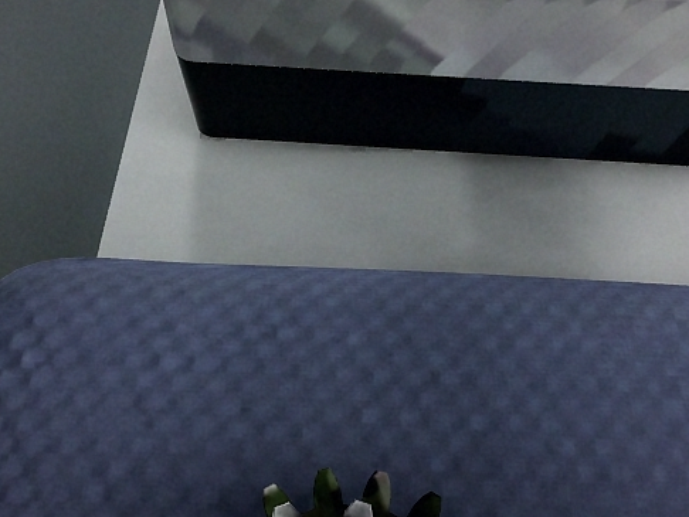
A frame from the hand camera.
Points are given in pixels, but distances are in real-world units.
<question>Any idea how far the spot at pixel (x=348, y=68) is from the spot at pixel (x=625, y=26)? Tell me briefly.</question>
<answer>It's about 73 millimeters.</answer>
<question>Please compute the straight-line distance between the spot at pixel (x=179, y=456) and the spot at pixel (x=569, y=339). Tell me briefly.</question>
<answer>Roughly 82 millimeters in a straight line.</answer>
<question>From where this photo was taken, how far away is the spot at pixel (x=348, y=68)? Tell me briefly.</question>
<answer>The spot at pixel (x=348, y=68) sits about 194 millimeters away.</answer>
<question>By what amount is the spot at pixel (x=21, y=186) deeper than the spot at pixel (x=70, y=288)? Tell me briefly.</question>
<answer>That's about 1016 millimeters.</answer>
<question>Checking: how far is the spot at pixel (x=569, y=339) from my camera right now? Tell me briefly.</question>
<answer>It's about 145 millimeters away.</answer>
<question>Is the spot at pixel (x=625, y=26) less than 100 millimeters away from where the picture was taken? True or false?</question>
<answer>False</answer>
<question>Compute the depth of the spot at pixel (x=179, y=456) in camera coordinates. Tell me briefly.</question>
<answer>Looks like 129 millimeters.</answer>
